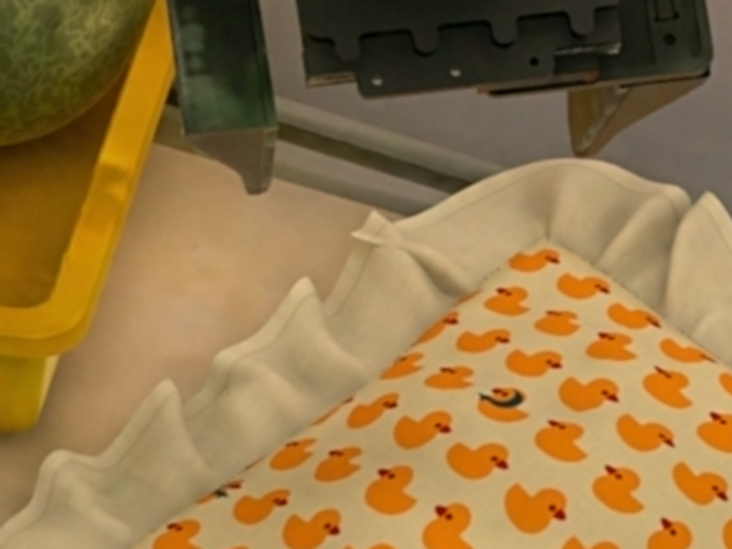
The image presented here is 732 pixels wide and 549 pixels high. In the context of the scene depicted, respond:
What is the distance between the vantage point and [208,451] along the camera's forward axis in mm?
1666

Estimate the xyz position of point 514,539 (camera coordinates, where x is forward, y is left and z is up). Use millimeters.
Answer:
(1598, -42, -75)

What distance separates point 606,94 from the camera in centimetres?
145.6

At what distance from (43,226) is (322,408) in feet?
0.466

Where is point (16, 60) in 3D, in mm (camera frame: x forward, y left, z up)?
(1725, 107, 65)

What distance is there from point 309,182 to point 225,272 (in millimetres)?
73

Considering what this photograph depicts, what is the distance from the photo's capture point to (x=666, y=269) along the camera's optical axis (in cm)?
170.4

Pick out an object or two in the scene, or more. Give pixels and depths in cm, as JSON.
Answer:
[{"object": "orange patterned pillow", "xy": [525, 495], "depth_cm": 160.2}]

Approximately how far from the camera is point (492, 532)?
159.8 cm

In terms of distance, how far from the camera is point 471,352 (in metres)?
1.659

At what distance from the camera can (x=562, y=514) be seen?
160.0cm

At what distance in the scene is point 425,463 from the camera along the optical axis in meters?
1.611

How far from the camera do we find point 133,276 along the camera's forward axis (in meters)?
1.757

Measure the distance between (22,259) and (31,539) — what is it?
14.7 centimetres

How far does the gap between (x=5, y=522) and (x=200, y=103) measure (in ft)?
0.943
